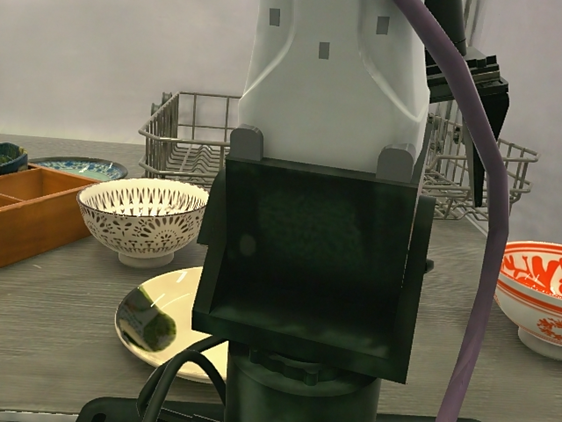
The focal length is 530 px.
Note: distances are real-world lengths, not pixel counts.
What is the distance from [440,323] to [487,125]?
0.28m

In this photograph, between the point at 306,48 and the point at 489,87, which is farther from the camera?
the point at 489,87

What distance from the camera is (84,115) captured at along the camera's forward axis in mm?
965

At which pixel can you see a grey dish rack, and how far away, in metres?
[169, 110], 0.774 metres

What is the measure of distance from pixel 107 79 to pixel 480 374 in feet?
2.68

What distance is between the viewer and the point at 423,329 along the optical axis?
40.2cm

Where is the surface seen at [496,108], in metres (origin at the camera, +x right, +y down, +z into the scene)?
(0.141, -0.067, 0.347)

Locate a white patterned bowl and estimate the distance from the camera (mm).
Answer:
[147, 211], 515 mm

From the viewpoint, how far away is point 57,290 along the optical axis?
0.41 meters

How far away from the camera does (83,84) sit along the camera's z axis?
94.8 cm

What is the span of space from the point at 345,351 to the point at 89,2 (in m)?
0.90

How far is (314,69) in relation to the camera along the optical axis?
0.16m

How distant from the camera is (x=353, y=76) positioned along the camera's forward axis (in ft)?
0.53

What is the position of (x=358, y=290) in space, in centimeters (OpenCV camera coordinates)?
(2.8, 2.9, 19.3)

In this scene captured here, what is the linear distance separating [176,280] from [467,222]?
403 millimetres

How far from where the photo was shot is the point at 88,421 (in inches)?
9.65

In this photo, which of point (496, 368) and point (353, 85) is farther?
point (496, 368)

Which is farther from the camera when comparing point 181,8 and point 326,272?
point 181,8

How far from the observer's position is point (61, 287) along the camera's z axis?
0.42 metres
